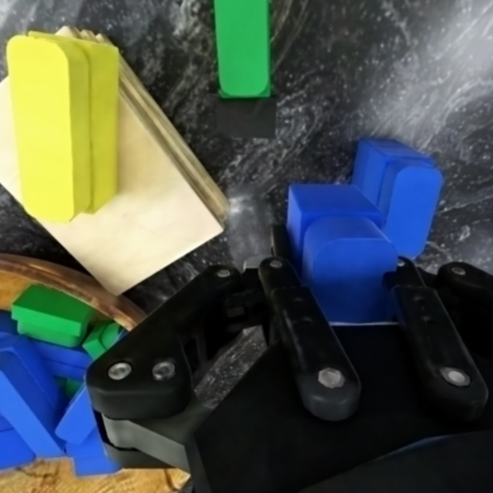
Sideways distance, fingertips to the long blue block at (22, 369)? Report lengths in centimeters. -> left 24.8
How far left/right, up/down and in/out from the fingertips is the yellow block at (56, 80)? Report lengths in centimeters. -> left 12.3, up 7.2, forward 2.7
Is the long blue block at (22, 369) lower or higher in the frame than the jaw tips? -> lower
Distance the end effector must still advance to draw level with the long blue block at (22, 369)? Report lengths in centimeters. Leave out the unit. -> 9.3
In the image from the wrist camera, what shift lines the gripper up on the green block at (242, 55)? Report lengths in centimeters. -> left 3.7, up 8.4
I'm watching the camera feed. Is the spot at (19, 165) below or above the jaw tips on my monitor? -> above
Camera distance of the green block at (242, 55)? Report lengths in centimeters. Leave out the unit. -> 19.7
